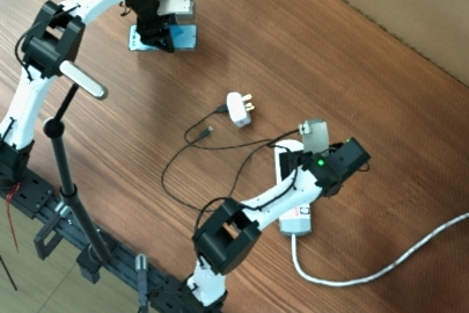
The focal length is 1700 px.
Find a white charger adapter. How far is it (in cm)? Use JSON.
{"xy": [235, 100], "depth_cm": 365.5}
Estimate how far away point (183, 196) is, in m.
3.617
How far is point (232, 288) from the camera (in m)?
3.555
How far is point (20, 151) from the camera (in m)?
3.438
